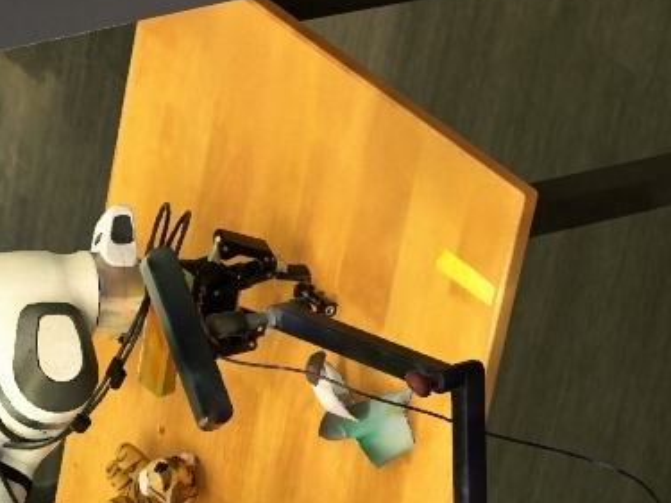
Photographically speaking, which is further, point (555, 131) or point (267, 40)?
point (555, 131)

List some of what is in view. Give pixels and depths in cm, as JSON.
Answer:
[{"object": "tiger plushie", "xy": [165, 487], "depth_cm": 461.5}]

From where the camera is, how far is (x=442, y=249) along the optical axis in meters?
4.268

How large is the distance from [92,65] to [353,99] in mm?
1659

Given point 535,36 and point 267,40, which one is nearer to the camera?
point 267,40

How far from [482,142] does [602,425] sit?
0.378 m

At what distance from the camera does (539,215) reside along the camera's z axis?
4.268m

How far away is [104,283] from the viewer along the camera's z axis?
169.98 inches

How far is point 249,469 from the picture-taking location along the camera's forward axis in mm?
4580

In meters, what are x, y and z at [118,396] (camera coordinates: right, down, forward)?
(-0.233, 0.156, 4.740)

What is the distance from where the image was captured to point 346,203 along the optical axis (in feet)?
14.349

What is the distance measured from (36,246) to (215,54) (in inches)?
65.92

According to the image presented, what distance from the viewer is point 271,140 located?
14.603ft

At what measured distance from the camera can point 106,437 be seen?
4773mm

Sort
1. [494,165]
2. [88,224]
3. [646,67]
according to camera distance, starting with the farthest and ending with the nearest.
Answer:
1. [88,224]
2. [646,67]
3. [494,165]

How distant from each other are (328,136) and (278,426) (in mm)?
334

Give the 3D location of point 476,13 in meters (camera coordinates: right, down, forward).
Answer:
(0.171, -0.287, 5.316)

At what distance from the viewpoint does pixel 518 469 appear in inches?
212.80
